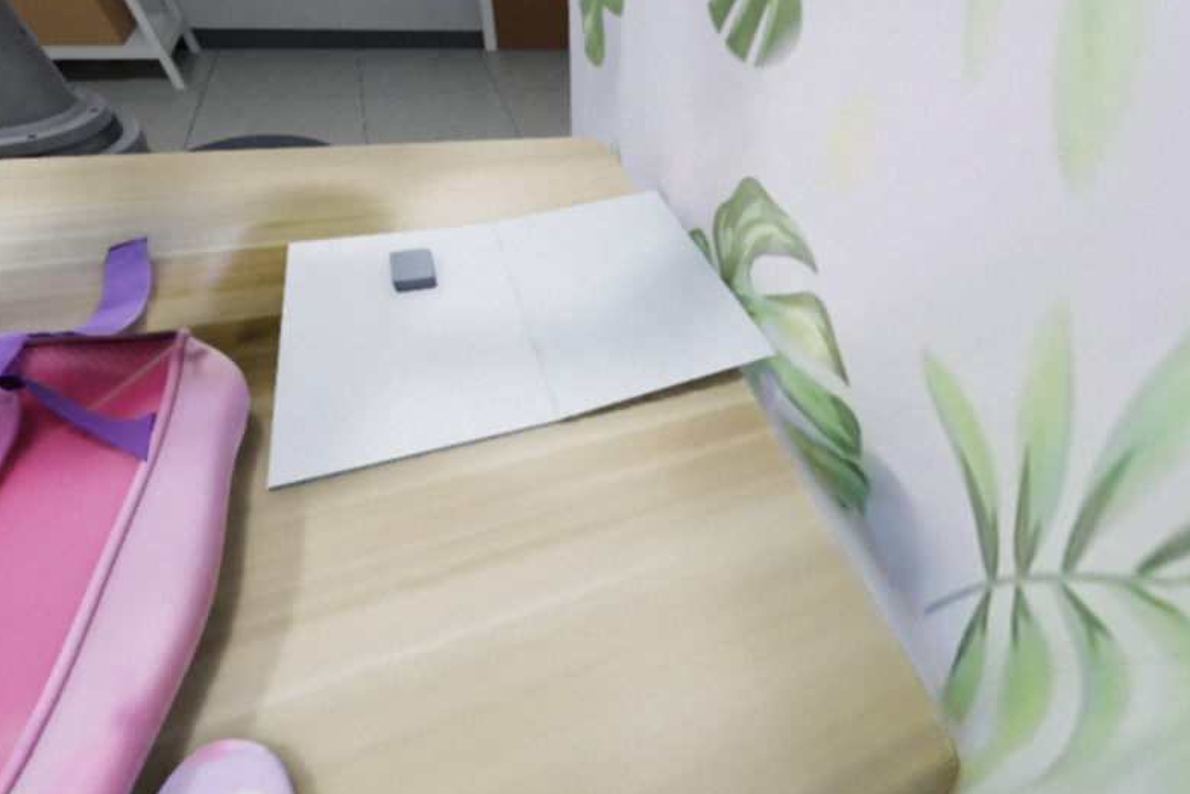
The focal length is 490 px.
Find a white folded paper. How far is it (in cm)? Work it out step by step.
Pixel: (468, 352)
Endpoints: (278, 368), (710, 265)
Size in pixels = √((710 - 278)² + (368 - 265)²) = 444 px
True size ≈ 29.8 cm
Distance from the camera = focal length · true size / size in pixels = 490 · 29.8 / 444 = 32.9 cm
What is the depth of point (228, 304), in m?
0.325
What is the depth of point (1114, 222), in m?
0.171
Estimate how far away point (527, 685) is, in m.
0.208
